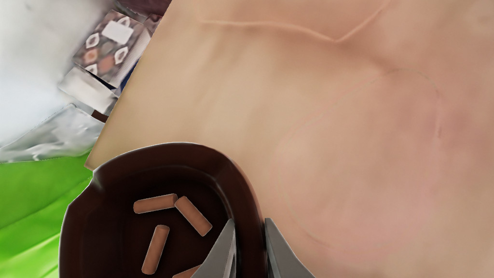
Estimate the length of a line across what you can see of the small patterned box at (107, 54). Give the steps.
True span ≈ 15.0 cm
Edge pixels: (93, 74), (133, 19)
Apparent span = √((133 - 93)² + (74 - 19)²) = 68 px
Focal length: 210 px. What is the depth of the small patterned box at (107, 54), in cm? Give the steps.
Depth = focal length × true span / apparent span = 210 × 15.0 / 68 = 46.3 cm
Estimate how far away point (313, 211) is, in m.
0.169
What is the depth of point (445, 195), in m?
0.160
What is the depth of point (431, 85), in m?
0.175
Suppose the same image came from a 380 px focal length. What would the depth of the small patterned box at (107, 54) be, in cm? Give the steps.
Depth = focal length × true span / apparent span = 380 × 15.0 / 68 = 83.8 cm
